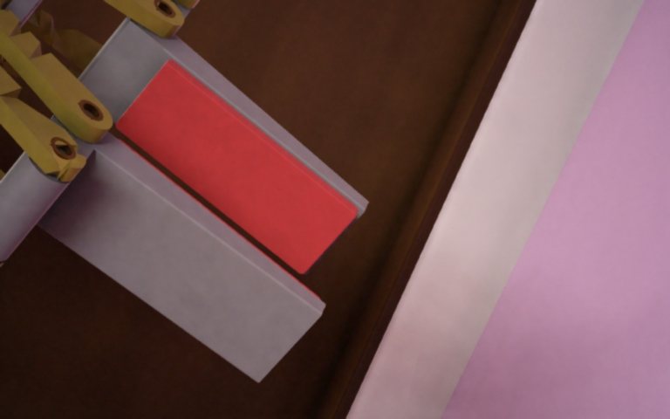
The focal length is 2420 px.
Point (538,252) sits 111 cm from the camera.
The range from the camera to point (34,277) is 120 cm.
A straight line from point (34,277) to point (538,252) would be 26 cm long.
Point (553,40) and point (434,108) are 9 cm apart.
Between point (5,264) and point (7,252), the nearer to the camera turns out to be point (7,252).
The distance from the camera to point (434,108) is 115 cm.
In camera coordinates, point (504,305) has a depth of 114 cm.
